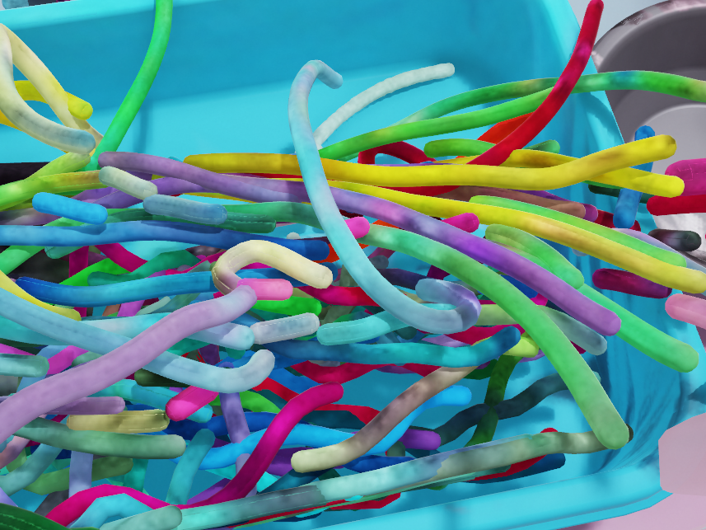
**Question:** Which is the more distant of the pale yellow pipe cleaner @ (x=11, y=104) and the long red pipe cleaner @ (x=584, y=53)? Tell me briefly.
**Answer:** It's the long red pipe cleaner.

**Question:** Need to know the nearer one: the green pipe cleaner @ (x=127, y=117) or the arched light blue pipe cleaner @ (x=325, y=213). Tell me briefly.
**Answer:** The arched light blue pipe cleaner.

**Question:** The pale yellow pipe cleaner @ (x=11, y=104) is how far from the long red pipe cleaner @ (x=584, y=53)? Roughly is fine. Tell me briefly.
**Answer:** That's roughly 20 cm.

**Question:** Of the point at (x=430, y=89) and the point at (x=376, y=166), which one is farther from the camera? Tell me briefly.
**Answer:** That's the point at (x=430, y=89).

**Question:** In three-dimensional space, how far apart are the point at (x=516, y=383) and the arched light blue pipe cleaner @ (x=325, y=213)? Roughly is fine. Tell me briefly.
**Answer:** Just about 13 cm.

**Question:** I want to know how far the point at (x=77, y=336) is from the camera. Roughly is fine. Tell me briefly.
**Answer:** That's 21 cm.

